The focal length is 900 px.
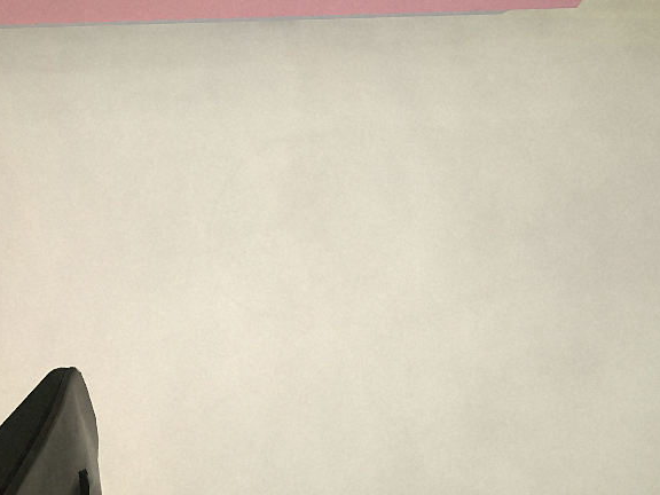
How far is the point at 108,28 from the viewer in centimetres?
44.6

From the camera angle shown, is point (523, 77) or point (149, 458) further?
point (149, 458)

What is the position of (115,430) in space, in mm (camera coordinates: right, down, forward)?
(-113, 96, 475)

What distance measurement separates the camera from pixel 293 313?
466 millimetres

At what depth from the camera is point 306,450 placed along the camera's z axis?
0.476 metres

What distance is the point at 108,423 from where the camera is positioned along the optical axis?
47.5 centimetres

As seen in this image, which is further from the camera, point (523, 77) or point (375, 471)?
point (375, 471)

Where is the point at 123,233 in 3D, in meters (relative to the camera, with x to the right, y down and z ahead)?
(-0.105, -0.007, 0.461)

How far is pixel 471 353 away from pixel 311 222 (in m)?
0.108

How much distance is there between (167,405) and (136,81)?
167mm

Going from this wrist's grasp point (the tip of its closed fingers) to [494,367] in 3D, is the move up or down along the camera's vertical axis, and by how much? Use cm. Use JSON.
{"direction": "down", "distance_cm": 4.2}

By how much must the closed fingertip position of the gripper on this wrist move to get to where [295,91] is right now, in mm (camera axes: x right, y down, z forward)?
(-25, -98, 337)

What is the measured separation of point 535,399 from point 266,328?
0.478 ft

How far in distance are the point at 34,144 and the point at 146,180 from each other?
0.058 meters

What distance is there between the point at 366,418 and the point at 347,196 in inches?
4.62

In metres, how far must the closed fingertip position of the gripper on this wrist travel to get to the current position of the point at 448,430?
0.373

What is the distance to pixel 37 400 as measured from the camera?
0.104 metres

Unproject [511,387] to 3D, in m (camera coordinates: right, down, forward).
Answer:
(0.095, 0.073, 0.470)

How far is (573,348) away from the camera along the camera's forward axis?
46.7 centimetres

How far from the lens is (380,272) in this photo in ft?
1.517

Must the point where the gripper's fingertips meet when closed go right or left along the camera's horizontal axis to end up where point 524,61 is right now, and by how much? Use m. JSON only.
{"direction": "right", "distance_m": 0.089}

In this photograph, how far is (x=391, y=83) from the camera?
0.449m

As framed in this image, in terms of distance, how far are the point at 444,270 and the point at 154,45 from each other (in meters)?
0.184

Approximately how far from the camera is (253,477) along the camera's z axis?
478mm
